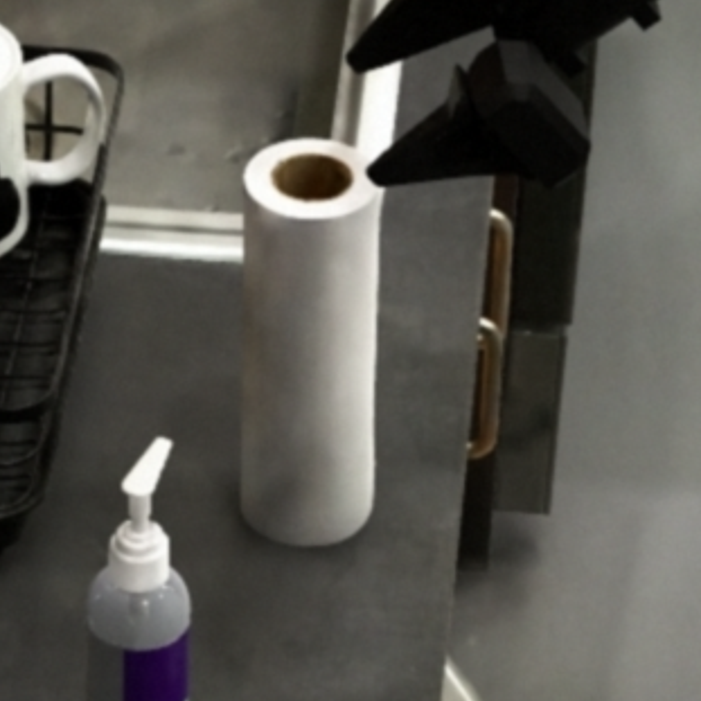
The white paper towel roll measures 0.2 ft across.
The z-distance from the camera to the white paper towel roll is 8.1 ft.
